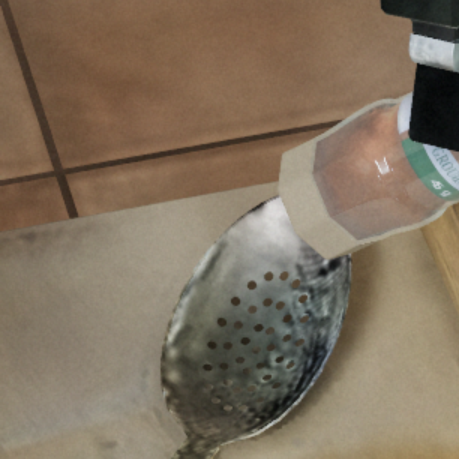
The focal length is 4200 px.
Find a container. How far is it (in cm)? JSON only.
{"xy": [365, 173], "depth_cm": 139.0}
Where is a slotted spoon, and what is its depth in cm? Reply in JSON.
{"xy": [183, 341], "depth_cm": 155.6}
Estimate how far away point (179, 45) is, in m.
3.225
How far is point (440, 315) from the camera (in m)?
1.589
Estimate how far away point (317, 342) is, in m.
1.550
